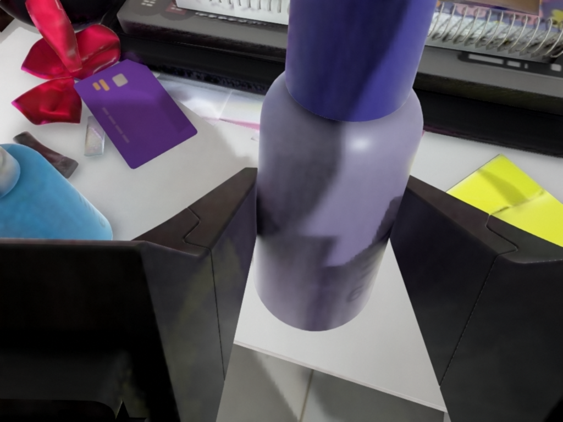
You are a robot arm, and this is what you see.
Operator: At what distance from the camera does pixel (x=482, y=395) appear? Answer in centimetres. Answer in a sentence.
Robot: The depth of pixel (x=482, y=395) is 6.7 cm.
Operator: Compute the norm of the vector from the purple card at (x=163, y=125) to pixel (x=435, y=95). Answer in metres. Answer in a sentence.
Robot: Measured in 3D, the distance from the purple card at (x=163, y=125) to pixel (x=435, y=95) is 0.198 m.
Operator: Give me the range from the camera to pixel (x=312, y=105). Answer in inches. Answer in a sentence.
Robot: Seen from the camera, pixel (x=312, y=105) lies at a depth of 2.4 in.
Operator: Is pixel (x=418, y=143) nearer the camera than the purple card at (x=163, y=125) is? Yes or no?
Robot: yes
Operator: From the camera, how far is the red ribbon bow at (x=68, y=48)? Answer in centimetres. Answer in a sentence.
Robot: The depth of the red ribbon bow at (x=68, y=48) is 27.5 cm.
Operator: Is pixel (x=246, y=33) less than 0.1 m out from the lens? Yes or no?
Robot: no
